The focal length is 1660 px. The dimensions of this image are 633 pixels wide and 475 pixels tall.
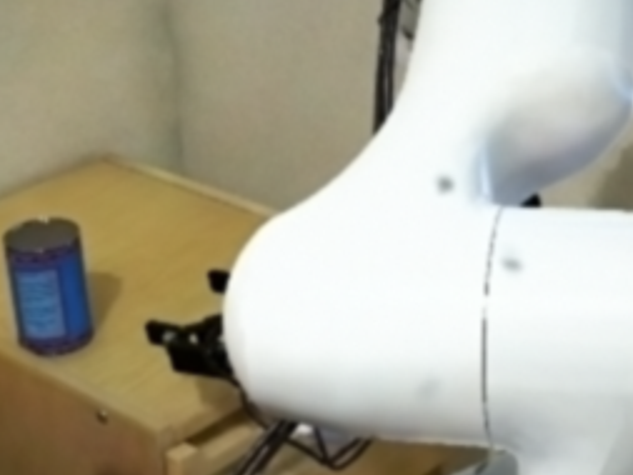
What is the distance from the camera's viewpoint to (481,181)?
2.522 ft

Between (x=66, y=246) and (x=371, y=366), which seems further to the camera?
(x=66, y=246)

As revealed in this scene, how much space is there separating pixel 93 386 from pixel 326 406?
82.1 centimetres

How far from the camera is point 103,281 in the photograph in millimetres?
1738

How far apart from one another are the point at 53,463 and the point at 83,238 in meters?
0.314

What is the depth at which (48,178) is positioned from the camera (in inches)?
78.41

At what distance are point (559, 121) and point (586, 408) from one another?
0.146 meters

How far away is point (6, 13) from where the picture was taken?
1.885 metres

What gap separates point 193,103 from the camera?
2078 millimetres

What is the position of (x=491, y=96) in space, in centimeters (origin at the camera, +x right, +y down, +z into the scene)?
(8.0, -6.4, 76.5)

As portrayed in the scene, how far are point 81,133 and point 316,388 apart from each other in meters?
1.316

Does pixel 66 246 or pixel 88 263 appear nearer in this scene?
pixel 66 246

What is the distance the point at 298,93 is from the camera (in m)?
1.921

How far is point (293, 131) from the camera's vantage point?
6.402 feet

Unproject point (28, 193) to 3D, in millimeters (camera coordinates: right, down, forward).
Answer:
(-342, -52, 1959)

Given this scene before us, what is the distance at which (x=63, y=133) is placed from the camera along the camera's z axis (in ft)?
6.526
